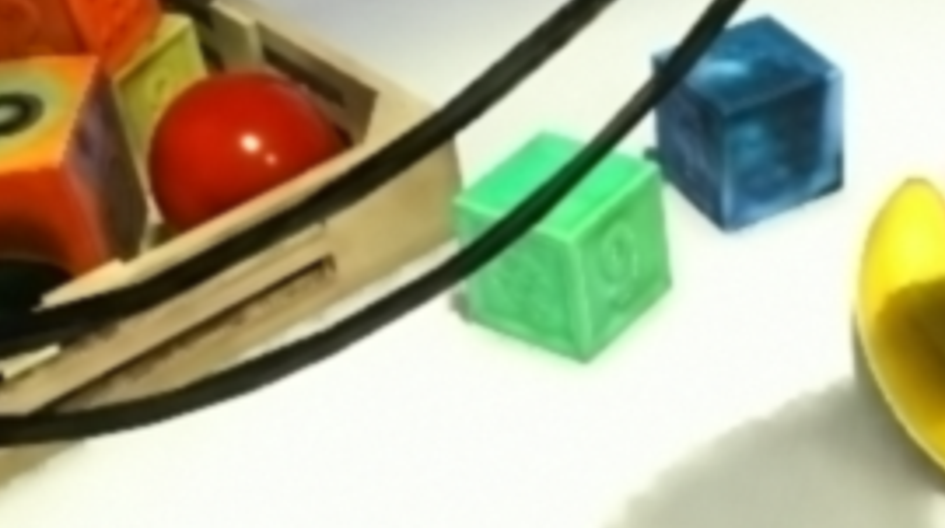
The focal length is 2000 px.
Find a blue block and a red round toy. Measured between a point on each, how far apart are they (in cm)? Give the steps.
Blue block: pixel (733, 103), depth ≈ 73.6 cm
Red round toy: pixel (222, 113), depth ≈ 72.4 cm
Gap across the image ≈ 18.6 cm
Depth gap = 73.6 - 72.4 = 1.2 cm
Distance = √(gap across the image² + depth gap²) = √(18.6² + 1.2²) = 18.6 cm
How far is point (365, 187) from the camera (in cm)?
36.8
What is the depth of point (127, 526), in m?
0.667
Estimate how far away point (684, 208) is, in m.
0.781
